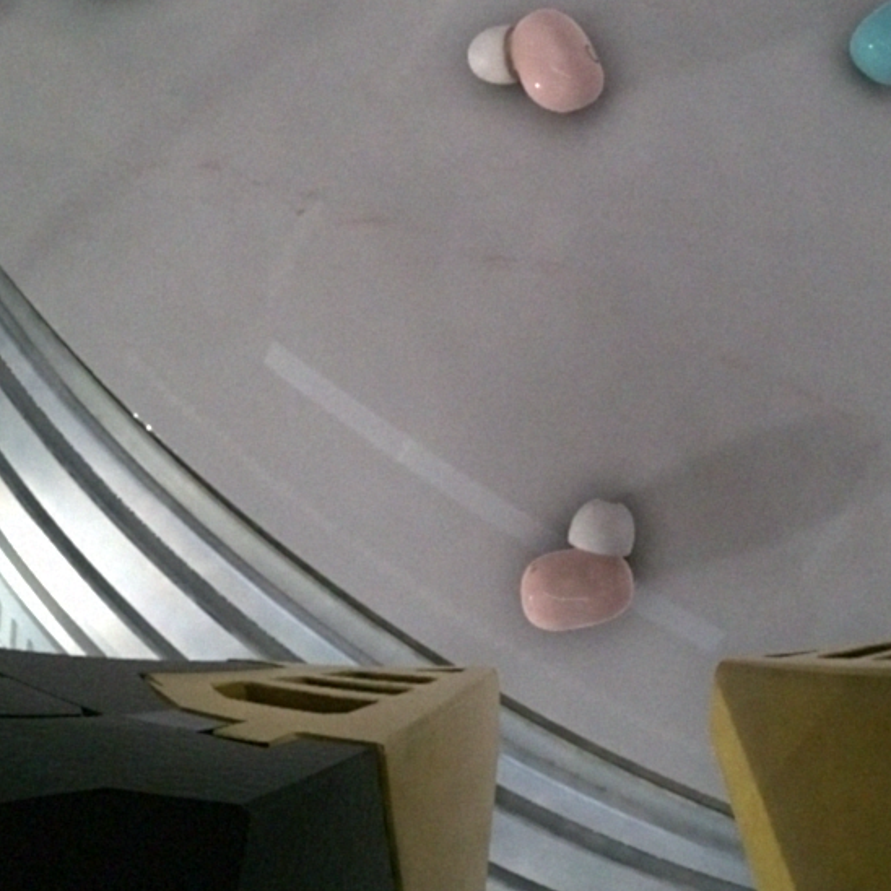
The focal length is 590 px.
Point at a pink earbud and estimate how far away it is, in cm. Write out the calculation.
Position in the image: (576, 579)
Opposite edges: (530, 565), (627, 565)
Apparent size = 627 - 530 = 97 px
True size ≈ 1.8 cm
Depth = focal length × true size / apparent size = 590 × 1.8 / 97 = 10.9 cm
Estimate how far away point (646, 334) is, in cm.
11.1
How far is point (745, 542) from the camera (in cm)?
10.9
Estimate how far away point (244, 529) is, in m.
0.132
